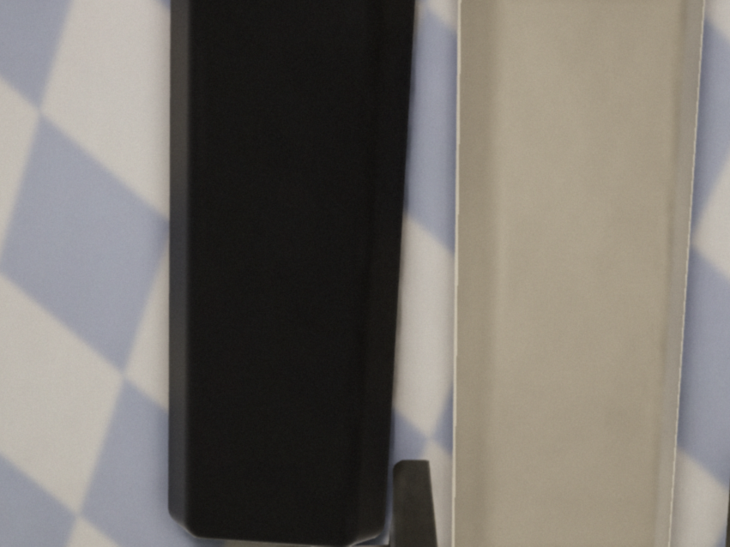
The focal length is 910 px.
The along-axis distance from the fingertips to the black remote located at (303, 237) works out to 1.0 cm.
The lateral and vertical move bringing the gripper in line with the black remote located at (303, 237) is 4.9 cm left and 4.6 cm up.
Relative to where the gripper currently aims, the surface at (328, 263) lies 4.5 cm left and 4.1 cm up.
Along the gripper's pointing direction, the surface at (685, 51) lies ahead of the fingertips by 1.1 cm.
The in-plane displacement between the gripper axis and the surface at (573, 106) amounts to 0.2 cm left and 6.9 cm up.
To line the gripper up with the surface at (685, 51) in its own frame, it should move 1.7 cm right and 7.9 cm up.
